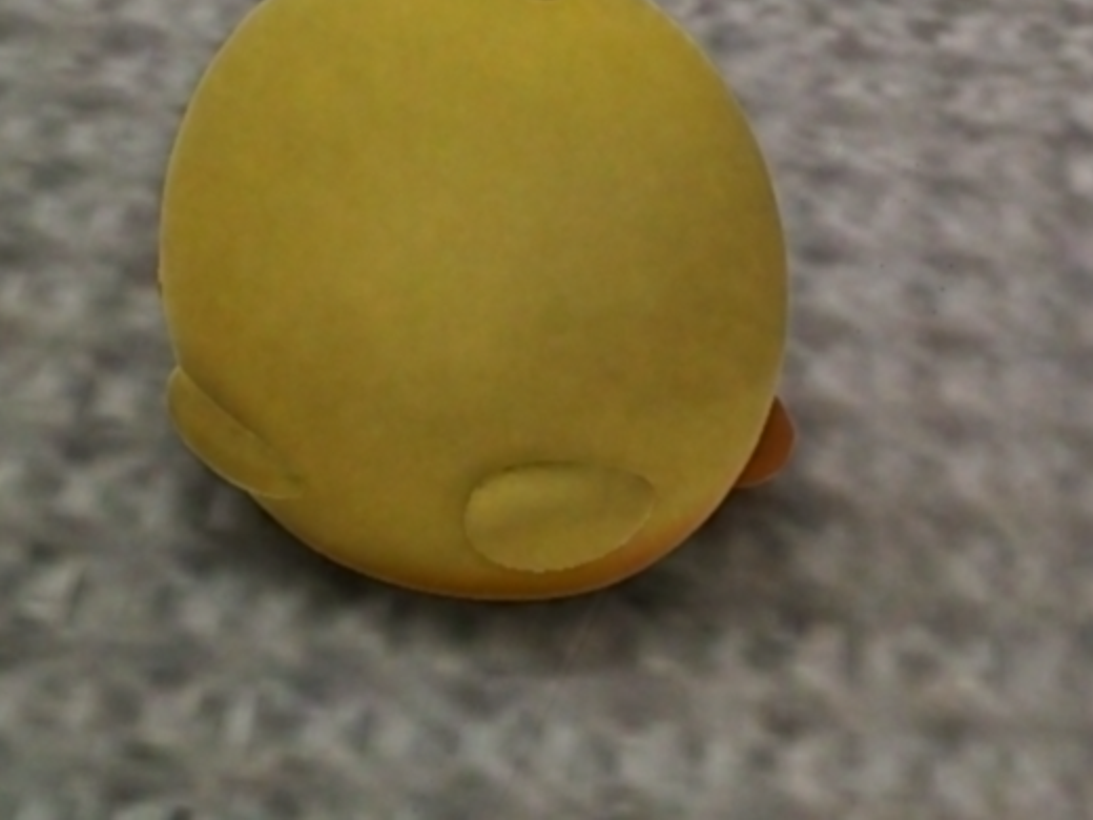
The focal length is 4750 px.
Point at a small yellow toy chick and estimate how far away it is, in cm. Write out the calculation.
Location: (480, 282)
Opposite edges: (158, 274), (785, 250)
Size in pixels = sqrt((785 - 158)^2 + (274 - 250)^2) = 627 px
Actual size ≈ 3.4 cm
Depth = focal length * actual size / size in pixels = 4750 * 3.4 / 627 = 25.8 cm
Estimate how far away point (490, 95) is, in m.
0.247
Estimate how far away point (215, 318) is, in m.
0.252
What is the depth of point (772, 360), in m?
0.258
